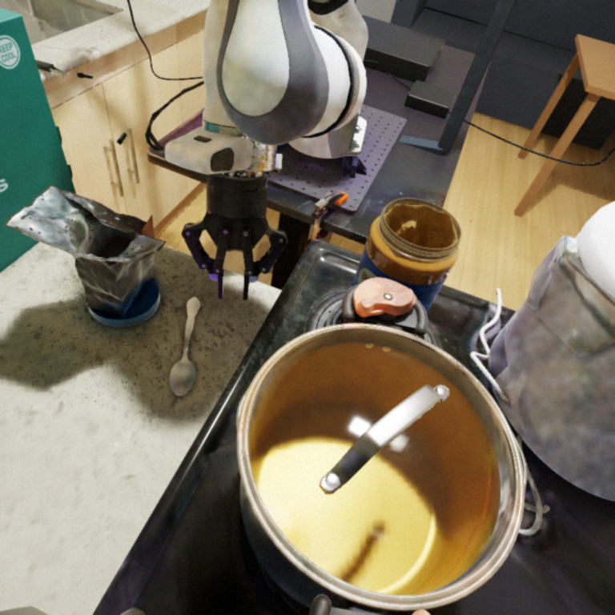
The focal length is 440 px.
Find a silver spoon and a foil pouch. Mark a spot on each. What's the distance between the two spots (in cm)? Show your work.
Silver spoon: at (183, 379), depth ≈ 56.2 cm
Foil pouch: at (107, 264), depth ≈ 51.3 cm
Offset across the image ≈ 16.1 cm
Depth offset = 56.2 − 51.3 = 4.9 cm
Straight-line distance = √(offset across the image² + depth offset²) = √(16.1² + 4.9²) = 16.8 cm
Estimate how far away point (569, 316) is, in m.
0.414
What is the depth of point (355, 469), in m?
0.295
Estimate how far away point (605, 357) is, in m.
0.386
